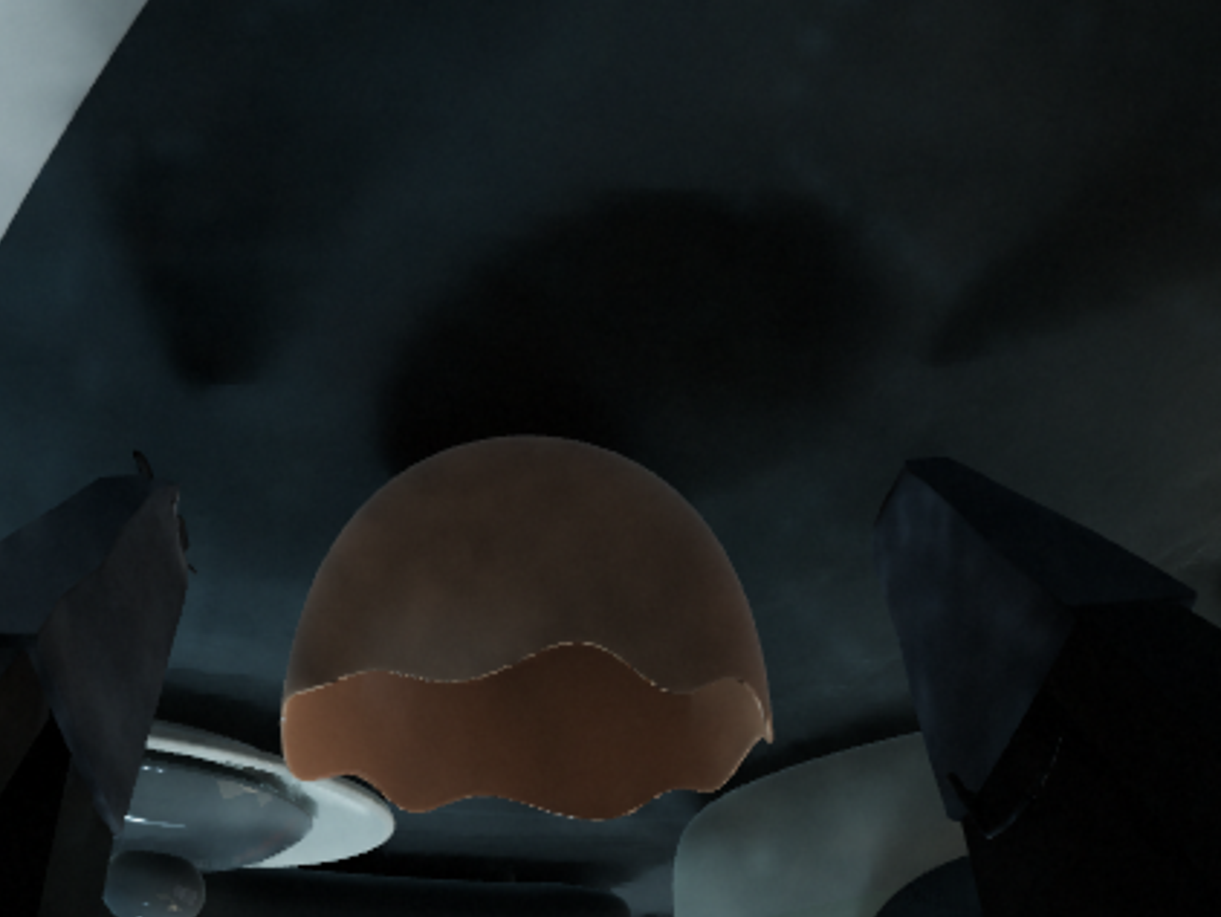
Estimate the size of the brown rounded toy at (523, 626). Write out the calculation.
Actual span ≈ 3.7 cm
Edges: (301, 616), (757, 637)
Apparent span = √((757 − 301)² + (637 − 616)²) = 456 px
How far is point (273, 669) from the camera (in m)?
0.149
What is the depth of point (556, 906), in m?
0.242
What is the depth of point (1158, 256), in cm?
8.3
